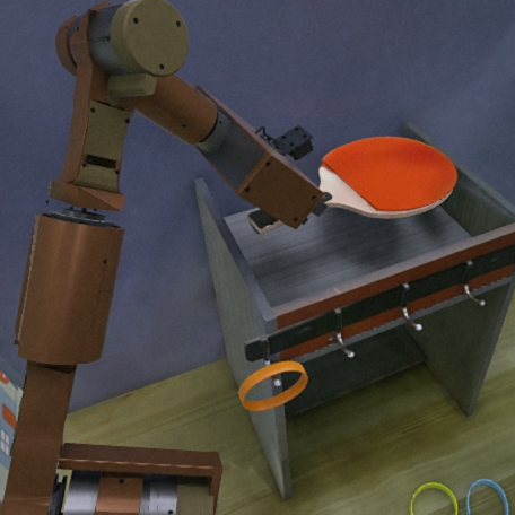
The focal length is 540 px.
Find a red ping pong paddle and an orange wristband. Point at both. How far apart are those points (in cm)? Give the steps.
Red ping pong paddle: pixel (372, 183), depth ~ 62.3 cm
Orange wristband: pixel (250, 380), depth ~ 52.8 cm
Difference in the image plane ~ 24.1 cm
Depth difference = 62.3 - 52.8 = 9.5 cm
Straight-line distance = sqrt(difference in the image plane**2 + depth difference**2) = sqrt(24.1**2 + 9.5**2) = 25.9 cm
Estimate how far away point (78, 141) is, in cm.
35.9
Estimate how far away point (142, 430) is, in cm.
85.8
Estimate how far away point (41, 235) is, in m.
0.35
